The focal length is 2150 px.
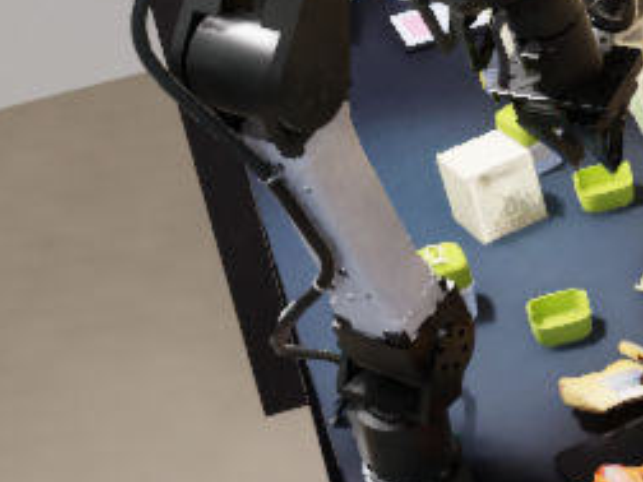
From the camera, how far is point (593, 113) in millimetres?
1550

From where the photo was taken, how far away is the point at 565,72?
1.53 meters

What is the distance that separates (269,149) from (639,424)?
37.3 centimetres

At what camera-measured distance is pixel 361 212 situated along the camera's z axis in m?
1.38

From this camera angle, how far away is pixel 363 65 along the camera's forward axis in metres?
2.06

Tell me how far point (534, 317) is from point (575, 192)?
0.602 feet

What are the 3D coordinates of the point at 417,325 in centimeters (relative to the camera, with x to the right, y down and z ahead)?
(6.4, 5.6, 144.0)

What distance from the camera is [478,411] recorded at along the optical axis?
1588 millimetres

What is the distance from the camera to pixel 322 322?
1723 mm

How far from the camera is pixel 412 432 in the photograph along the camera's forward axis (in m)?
1.48

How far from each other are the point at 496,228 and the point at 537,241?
35mm

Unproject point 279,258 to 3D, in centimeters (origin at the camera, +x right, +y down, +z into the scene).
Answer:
(-3.5, 1.5, 181.1)

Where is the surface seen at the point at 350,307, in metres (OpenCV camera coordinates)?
(0.020, 0.044, 1.440)

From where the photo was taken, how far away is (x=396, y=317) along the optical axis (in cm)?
142.6

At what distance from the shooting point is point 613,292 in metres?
1.68
